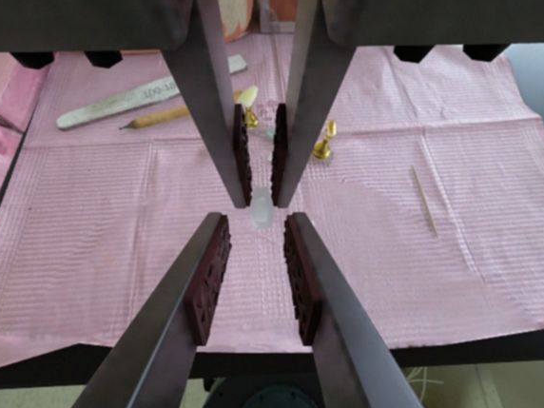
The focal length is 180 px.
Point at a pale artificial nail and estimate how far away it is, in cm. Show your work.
Pixel: (259, 190)
Edge pixels: (262, 187), (262, 228)
Size in the image = 228 - 187 = 41 px
Actual size: about 2.0 cm
Depth = focal length * actual size / size in the image = 180 * 2.0 / 41 = 8.8 cm
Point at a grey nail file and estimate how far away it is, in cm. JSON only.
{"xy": [167, 88], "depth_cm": 16.3}
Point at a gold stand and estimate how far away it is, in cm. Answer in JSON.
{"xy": [253, 123], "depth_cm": 14.6}
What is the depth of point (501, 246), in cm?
12.8
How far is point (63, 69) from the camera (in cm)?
17.3
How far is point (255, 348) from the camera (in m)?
0.108
